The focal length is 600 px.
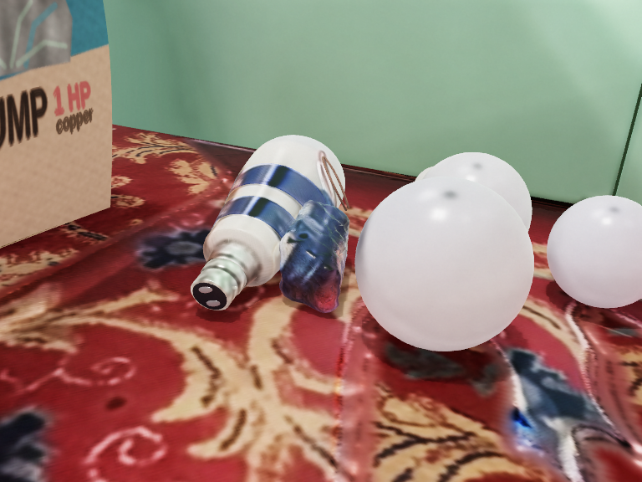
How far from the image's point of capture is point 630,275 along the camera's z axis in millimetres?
307

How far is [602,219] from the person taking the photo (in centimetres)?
31.1

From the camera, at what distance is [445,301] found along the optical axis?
249 mm

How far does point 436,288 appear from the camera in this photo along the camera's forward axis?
0.815 ft

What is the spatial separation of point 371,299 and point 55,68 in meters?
0.221

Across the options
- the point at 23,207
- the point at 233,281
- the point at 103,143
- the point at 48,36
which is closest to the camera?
the point at 233,281

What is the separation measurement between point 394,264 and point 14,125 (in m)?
0.219

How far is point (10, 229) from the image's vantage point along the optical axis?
1.166ft

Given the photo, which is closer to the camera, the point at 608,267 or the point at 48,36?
the point at 608,267

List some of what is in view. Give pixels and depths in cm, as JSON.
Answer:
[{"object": "large round white bulb", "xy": [430, 284], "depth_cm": 24.9}]

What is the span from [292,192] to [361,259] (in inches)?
3.46

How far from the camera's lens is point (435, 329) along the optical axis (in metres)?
0.257

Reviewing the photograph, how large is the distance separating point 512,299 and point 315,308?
0.332 ft

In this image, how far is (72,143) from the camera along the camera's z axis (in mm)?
370

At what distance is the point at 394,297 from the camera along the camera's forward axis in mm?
258

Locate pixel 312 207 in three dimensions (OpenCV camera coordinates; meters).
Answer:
(-0.005, -0.018, 0.331)

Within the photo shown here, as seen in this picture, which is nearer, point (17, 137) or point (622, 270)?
point (622, 270)

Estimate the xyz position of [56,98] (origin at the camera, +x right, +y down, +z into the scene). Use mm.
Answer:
(-151, -81, 344)
